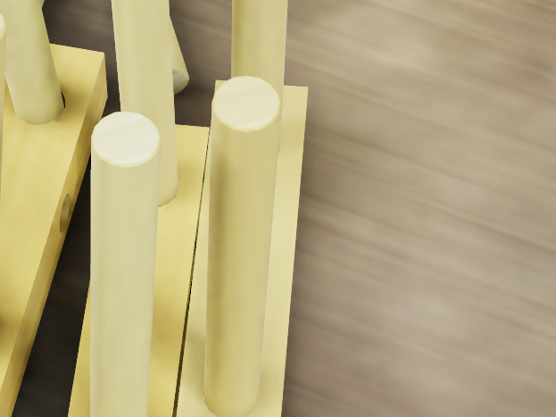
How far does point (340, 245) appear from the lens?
356mm

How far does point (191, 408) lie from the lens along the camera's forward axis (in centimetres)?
31.9

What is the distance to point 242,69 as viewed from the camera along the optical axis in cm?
32.4

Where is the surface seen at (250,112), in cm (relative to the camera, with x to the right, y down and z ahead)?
(-0.4, -1.3, 24.8)

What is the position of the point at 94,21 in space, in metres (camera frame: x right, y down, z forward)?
(-0.038, -0.039, 0.384)

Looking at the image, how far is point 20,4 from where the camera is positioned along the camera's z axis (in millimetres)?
318

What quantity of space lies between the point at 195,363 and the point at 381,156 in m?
0.067

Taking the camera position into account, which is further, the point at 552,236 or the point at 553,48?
the point at 553,48

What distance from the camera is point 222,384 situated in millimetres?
308

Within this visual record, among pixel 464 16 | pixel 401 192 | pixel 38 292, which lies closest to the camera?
pixel 38 292

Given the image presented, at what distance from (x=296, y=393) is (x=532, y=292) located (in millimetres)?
50

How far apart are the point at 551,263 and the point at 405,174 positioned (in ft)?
0.110

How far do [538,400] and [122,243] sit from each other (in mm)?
111

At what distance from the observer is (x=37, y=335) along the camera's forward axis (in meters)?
0.343

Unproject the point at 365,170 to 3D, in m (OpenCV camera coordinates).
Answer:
(0.017, -0.008, 0.366)

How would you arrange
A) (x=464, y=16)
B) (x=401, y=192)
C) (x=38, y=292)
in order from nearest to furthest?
(x=38, y=292)
(x=401, y=192)
(x=464, y=16)

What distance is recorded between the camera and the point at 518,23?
15.23 inches

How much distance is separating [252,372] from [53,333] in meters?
0.053

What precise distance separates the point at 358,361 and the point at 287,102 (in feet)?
0.169

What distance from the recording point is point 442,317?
34.8 cm

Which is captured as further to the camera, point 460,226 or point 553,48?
point 553,48

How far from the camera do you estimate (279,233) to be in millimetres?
339
